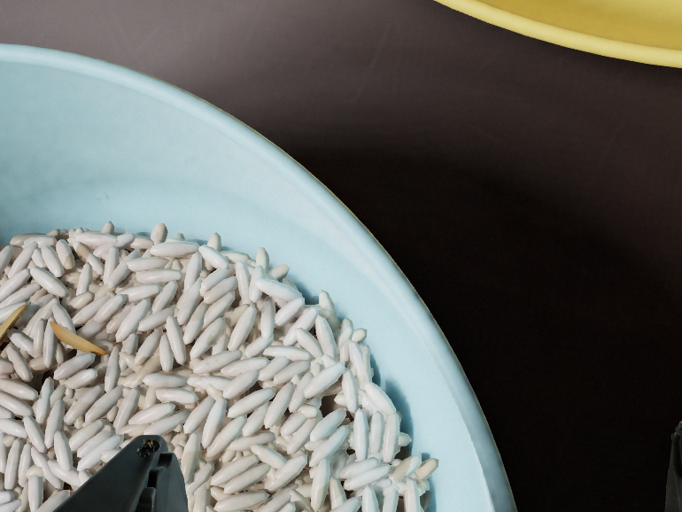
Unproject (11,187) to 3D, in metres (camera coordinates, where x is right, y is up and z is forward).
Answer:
(-0.043, 0.009, 0.160)

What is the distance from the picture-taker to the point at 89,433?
0.502 ft

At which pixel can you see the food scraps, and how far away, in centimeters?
(172, 362), 15.5 centimeters

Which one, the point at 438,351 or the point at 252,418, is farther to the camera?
the point at 252,418

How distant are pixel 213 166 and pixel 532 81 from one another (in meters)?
0.044

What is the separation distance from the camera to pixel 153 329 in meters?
0.159

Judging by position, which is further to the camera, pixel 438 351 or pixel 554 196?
pixel 554 196

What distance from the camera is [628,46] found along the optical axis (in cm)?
12.8

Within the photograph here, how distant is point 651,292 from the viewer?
0.150 meters

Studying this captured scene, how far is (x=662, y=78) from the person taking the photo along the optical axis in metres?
0.150

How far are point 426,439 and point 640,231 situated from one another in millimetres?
38

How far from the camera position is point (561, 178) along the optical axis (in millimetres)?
154

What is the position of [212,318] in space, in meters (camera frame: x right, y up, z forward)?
(-0.017, -0.008, 0.157)

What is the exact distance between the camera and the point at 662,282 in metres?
0.150

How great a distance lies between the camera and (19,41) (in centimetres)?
17.6

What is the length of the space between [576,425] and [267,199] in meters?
0.049

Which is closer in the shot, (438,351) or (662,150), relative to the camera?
(438,351)
